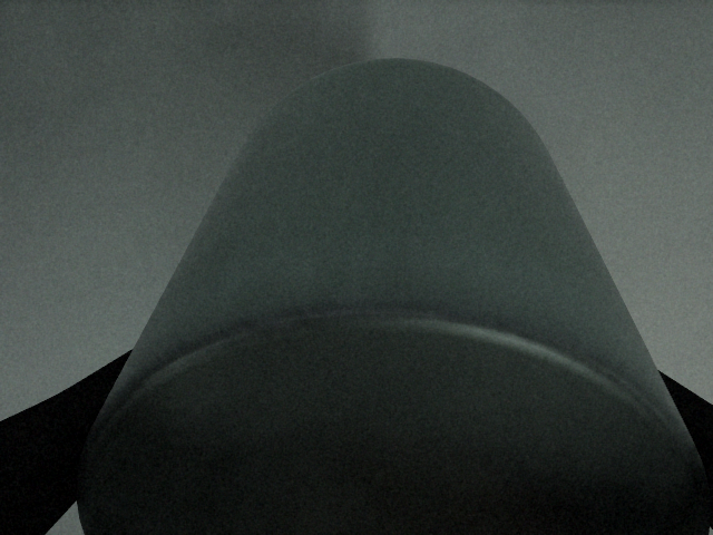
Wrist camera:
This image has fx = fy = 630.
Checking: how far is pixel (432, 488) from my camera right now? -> 2.6 inches.
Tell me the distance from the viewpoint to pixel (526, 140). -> 4.0 inches.
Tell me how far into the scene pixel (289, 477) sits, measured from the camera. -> 2.6 inches.
